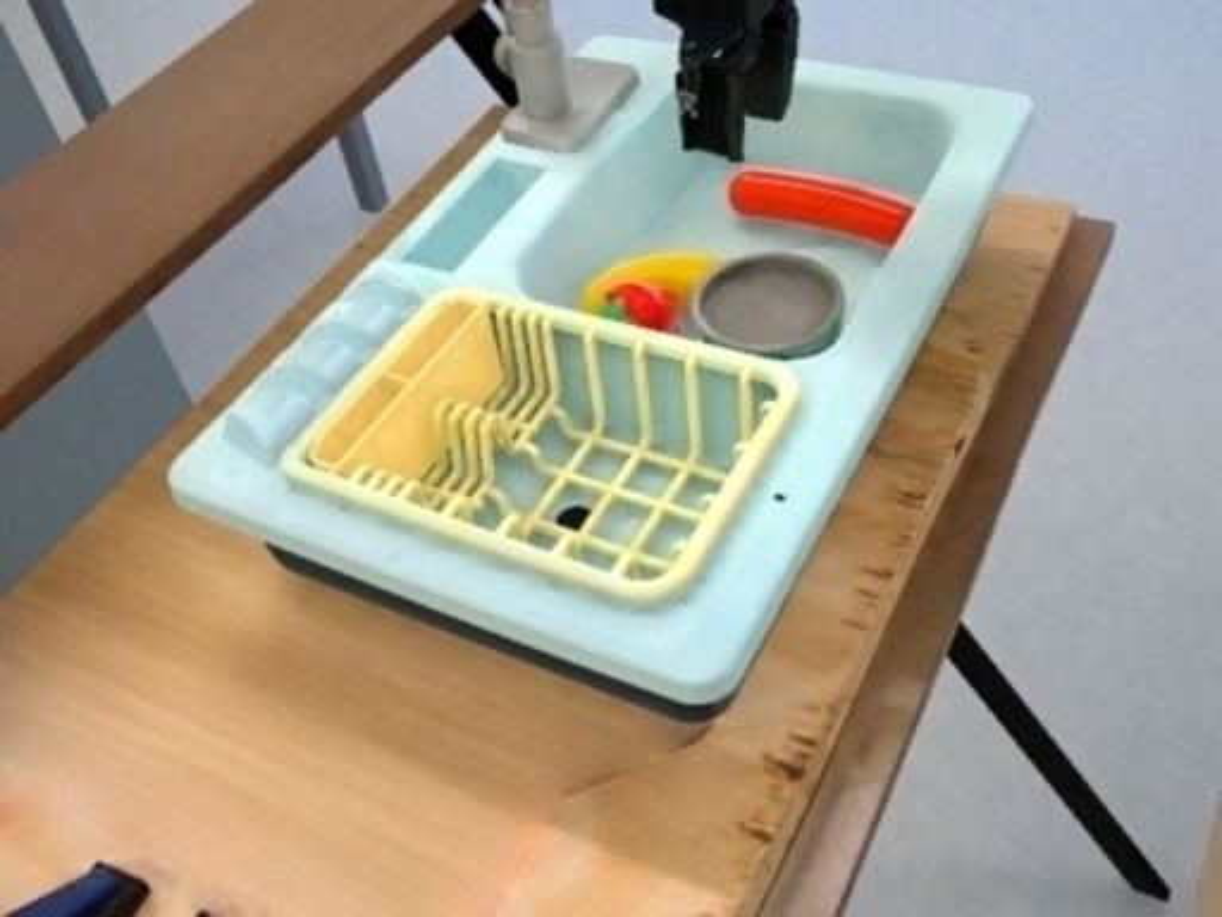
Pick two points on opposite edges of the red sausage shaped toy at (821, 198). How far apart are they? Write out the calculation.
True size ≈ 2.6 cm
Opposite edges: (814, 229), (826, 179)
Size in the image = √((826 - 814)² + (229 - 179)²) = 51 px
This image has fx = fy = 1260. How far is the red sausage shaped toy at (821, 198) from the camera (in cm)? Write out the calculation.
Depth = focal length · true size / size in the image = 1260 · 2.6 / 51 = 64.2 cm
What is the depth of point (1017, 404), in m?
0.620
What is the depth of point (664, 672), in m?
0.423
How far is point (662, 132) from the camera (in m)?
0.687
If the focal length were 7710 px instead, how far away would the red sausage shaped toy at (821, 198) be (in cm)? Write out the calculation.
Depth = focal length · true size / size in the image = 7710 · 2.6 / 51 = 393.1 cm
